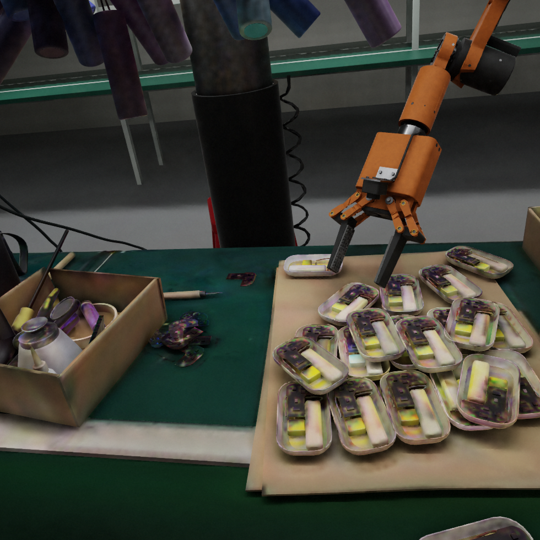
Looking through the camera, the yellow screwdriver at pixel 24,318 is about 0.637 metres away.
From the viewpoint of this photo, the surface at 449,490 is 0.404 metres away.
From the viewpoint of this photo, the surface at 323,422 is 0.466 metres away.
The camera depth at the surface at 146,280 is 0.639 metres.
